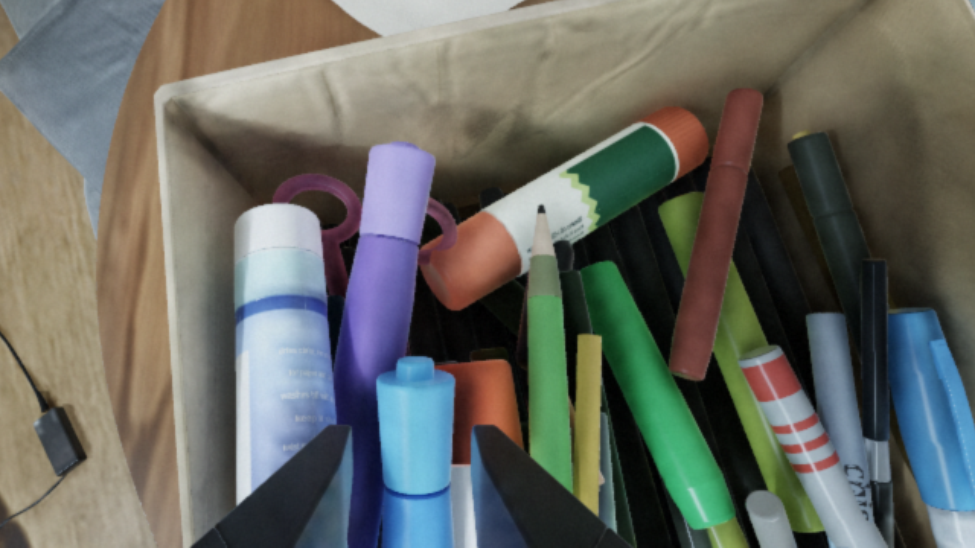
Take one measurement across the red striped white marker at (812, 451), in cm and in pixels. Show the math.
Actual span ≈ 1.2 cm
Edge pixels: (790, 463), (831, 442)
Apparent span = sqrt((831 - 790)^2 + (463 - 442)^2) = 46 px
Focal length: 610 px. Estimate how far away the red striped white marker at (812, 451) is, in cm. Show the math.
Distance from the camera = focal length * actual span / apparent span = 610 * 1.2 / 46 = 15.9 cm
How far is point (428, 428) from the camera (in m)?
0.132
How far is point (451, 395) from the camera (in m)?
0.136
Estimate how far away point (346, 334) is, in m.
0.148
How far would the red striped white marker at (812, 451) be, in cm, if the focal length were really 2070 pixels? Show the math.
Distance from the camera = focal length * actual span / apparent span = 2070 * 1.2 / 46 = 54.0 cm
